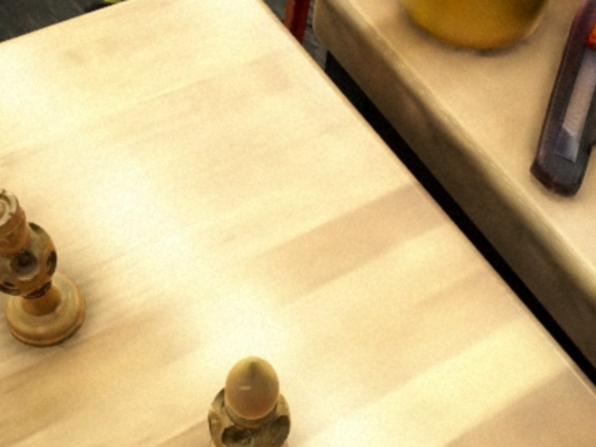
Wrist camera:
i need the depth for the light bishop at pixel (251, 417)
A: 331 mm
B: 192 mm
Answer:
B
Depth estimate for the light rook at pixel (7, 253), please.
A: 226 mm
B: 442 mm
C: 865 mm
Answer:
A
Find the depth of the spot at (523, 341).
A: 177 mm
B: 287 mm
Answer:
B
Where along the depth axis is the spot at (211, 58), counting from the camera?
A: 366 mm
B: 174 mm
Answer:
A
